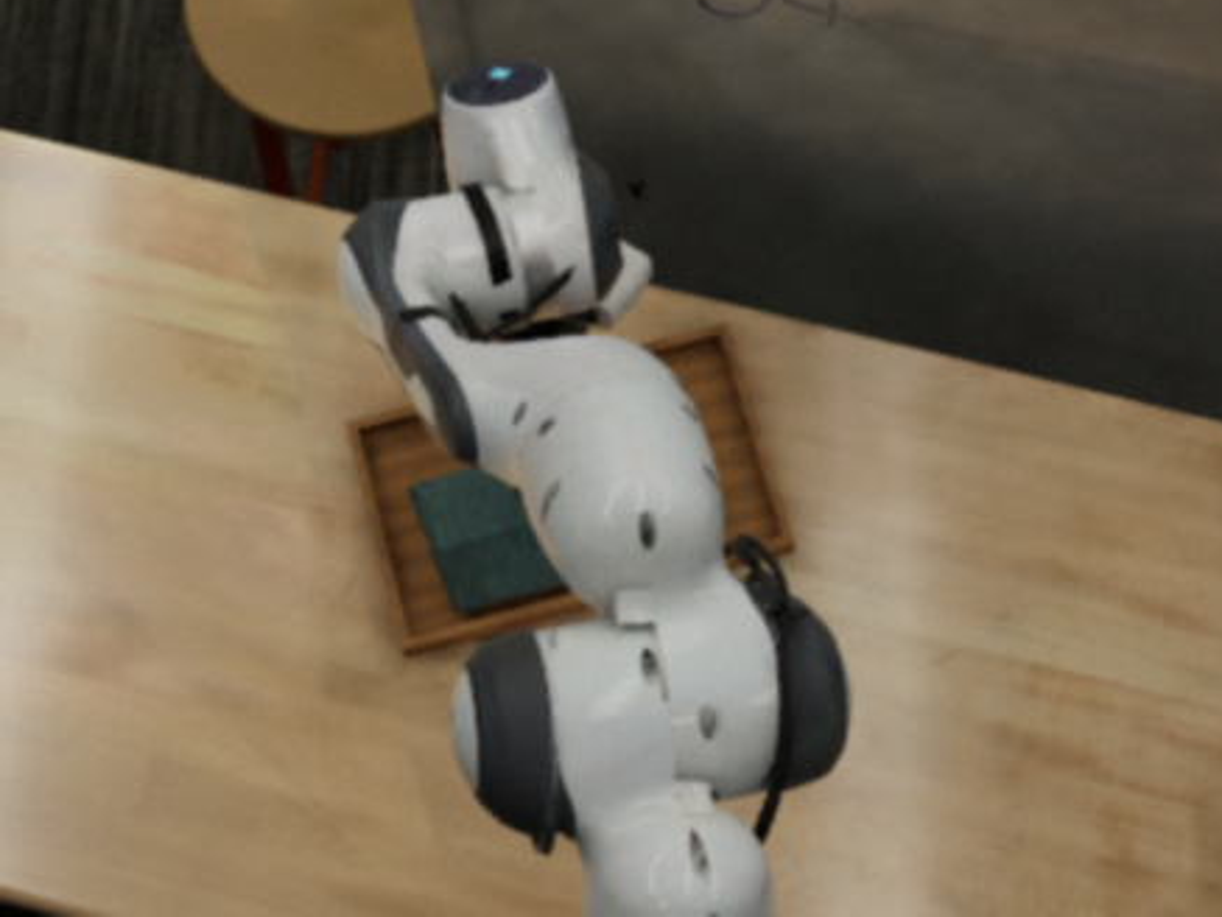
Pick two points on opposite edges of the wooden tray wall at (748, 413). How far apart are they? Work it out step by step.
True size: about 18.6 cm
Edges: (723, 332), (791, 553)
Size in pixels = sqrt((791 - 723)^2 + (553 - 332)^2) = 231 px
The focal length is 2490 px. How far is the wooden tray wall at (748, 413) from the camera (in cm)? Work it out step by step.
Distance = focal length * true size / size in pixels = 2490 * 18.6 / 231 = 200.5 cm
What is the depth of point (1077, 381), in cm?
236.9
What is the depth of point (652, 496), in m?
1.327
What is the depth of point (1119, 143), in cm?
190.2
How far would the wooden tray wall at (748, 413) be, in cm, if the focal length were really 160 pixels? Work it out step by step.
Distance = focal length * true size / size in pixels = 160 * 18.6 / 231 = 12.9 cm
